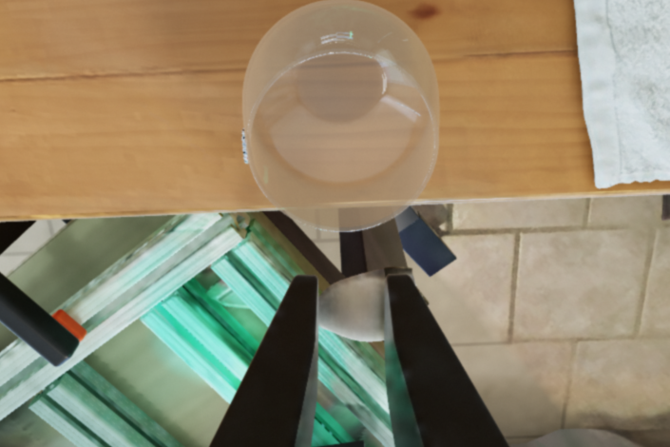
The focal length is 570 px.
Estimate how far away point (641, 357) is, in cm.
144.3
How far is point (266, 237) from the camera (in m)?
0.44
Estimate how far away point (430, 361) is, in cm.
8.3
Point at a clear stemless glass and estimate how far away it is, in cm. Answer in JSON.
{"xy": [374, 156], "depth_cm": 29.6}
